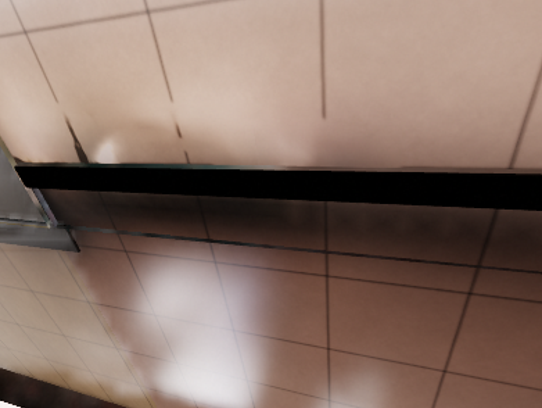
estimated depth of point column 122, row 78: 40.4cm
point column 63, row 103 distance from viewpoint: 44.3cm
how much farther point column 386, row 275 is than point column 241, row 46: 10.8cm
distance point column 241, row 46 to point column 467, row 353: 46.2cm
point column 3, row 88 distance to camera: 45.4cm
